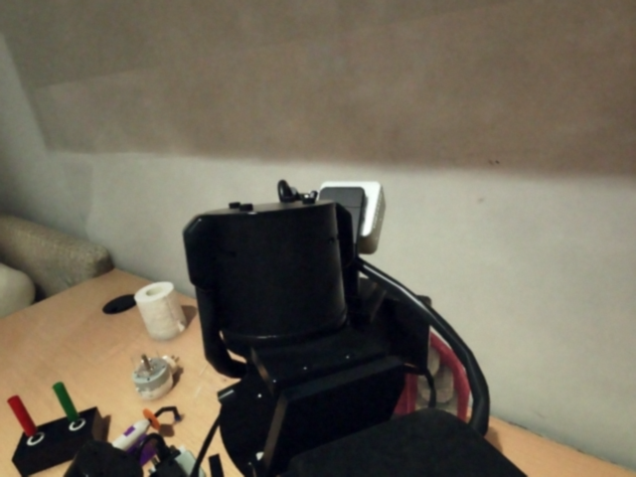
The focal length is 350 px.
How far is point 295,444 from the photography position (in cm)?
10.7

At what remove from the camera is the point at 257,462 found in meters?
0.110

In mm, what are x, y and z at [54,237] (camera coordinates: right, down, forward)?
(-863, -5, 1159)

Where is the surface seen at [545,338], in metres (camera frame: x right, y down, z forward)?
(0.278, 0.122, 0.434)

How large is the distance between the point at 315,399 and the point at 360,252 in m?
0.118

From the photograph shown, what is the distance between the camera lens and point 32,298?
1.304 meters

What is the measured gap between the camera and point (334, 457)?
9.1 centimetres

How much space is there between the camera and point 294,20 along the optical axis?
461 millimetres

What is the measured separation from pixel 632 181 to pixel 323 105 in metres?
0.349

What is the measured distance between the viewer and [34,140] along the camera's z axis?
3.554 feet

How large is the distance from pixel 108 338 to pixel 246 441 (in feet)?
2.505

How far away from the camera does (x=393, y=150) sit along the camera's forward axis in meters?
0.453

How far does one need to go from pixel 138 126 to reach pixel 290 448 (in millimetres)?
798

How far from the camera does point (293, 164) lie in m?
0.552

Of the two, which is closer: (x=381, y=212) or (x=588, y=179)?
(x=381, y=212)

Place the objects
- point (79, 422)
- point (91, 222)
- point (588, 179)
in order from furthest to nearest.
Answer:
point (91, 222) → point (79, 422) → point (588, 179)

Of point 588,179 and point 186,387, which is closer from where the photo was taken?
point 588,179
